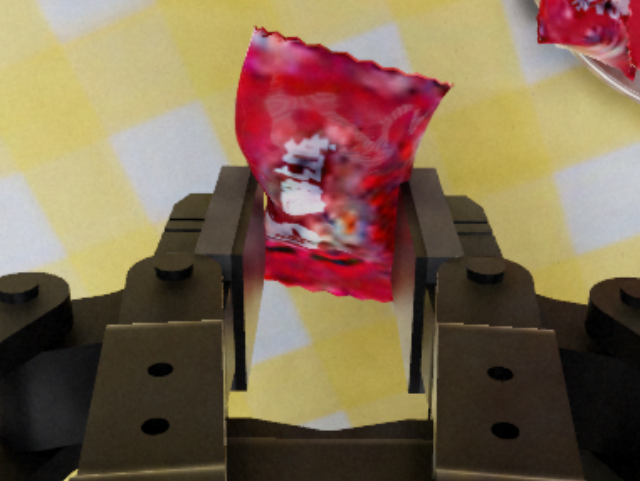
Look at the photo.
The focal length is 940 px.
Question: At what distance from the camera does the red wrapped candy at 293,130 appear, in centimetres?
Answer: around 14.4 cm

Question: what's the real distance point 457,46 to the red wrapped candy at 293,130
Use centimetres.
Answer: around 11.1 cm

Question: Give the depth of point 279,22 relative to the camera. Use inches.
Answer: around 9.4 in

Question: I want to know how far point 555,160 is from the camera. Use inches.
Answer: around 10.1 in

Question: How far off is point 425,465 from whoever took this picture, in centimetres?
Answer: around 8.7 cm

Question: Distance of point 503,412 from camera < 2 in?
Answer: no

